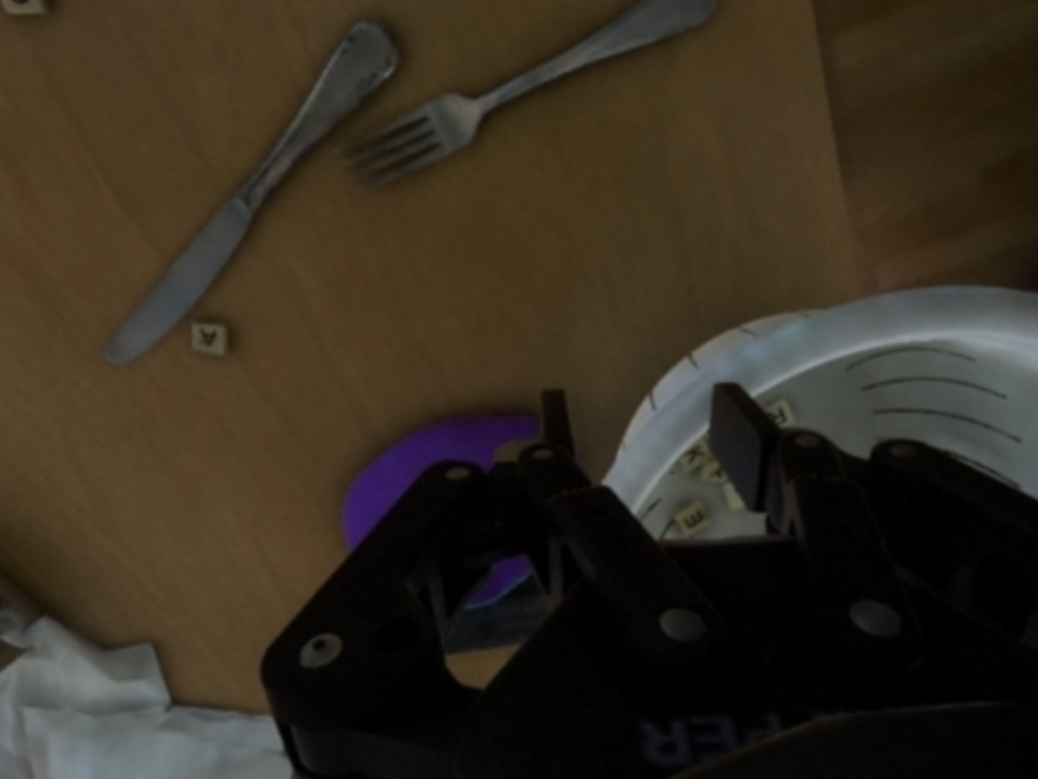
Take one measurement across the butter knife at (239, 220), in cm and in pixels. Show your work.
Physical size ≈ 24.5 cm
Edges: (130, 360), (388, 30)
Size in the image = √((388 − 130)² + (360 − 30)²) = 419 px
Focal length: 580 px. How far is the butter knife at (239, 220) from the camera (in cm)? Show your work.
Depth = focal length × physical size ÷ size in the image = 580 × 24.5 ÷ 419 = 33.9 cm
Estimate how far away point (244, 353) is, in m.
0.355
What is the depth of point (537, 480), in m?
0.115
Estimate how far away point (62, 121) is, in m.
0.304
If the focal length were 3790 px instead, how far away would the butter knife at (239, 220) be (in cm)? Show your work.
Depth = focal length × physical size ÷ size in the image = 3790 × 24.5 ÷ 419 = 221.6 cm
